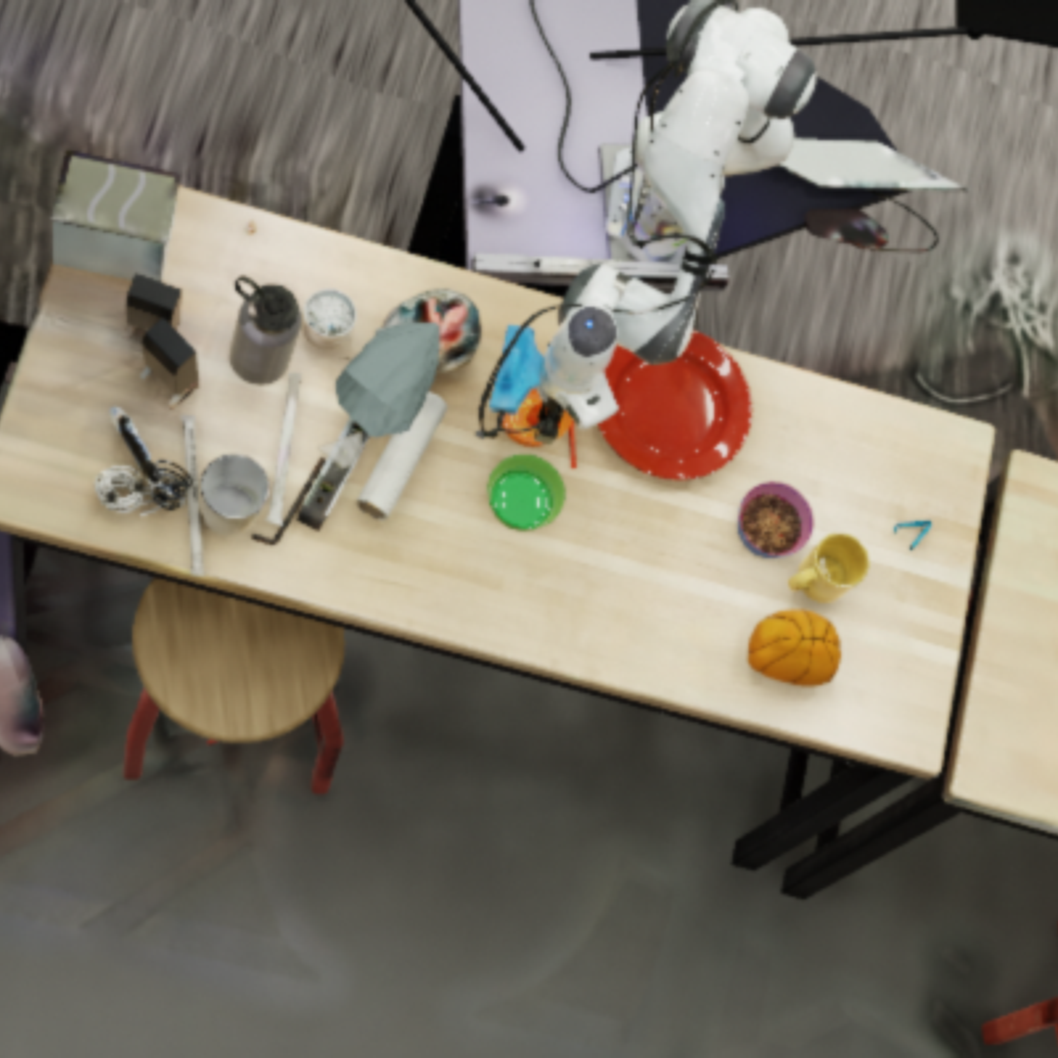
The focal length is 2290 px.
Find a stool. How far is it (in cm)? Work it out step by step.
Location: (210, 636)
Opposite edges: (140, 678), (333, 692)
Size in the image = √((333 − 140)² + (692 − 678)²) = 194 px
True size ≈ 30.2 cm
Distance from the camera = focal length × true size / size in the image = 2290 × 30.2 / 194 = 356.5 cm
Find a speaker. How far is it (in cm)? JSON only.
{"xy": [146, 297], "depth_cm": 328.6}
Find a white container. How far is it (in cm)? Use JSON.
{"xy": [321, 313], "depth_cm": 347.8}
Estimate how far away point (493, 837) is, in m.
4.322
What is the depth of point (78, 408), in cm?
338.4
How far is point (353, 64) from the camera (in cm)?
474.7
